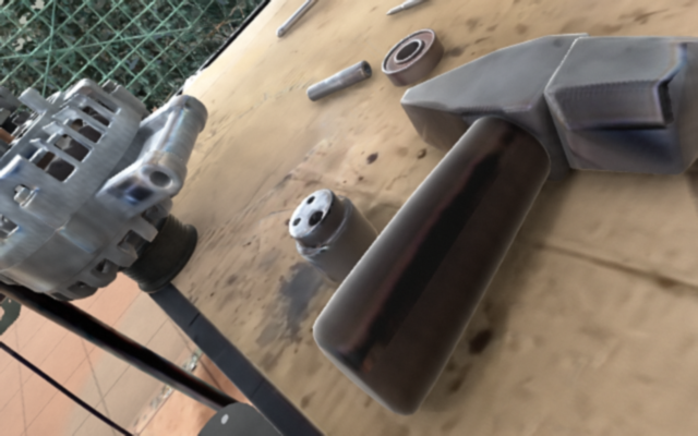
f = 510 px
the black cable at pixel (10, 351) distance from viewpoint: 66.3 cm
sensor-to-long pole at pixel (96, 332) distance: 71.6 cm
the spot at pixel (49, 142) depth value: 27.1 cm
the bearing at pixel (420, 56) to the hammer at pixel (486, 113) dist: 12.9 cm
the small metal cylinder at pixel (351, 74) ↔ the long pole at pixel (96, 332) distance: 57.1 cm
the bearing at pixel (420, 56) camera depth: 30.7 cm
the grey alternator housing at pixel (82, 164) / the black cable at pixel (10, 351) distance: 53.2 cm
